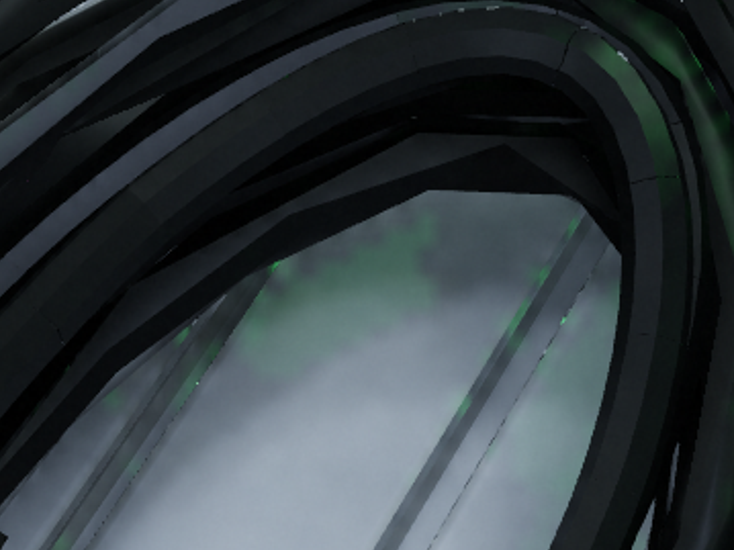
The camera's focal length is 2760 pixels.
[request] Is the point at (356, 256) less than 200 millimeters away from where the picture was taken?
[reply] nope
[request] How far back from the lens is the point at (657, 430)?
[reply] It's about 250 millimeters away.
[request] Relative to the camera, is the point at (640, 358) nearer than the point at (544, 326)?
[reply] yep
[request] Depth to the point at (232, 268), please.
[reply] About 269 millimeters from the camera.
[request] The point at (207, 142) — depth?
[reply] Around 263 millimeters.
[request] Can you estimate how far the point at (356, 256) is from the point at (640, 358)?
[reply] They're about 55 millimeters apart.
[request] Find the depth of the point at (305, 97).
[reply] The point at (305, 97) sits about 262 millimeters away.
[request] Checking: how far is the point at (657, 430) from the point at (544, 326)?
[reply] roughly 51 millimeters
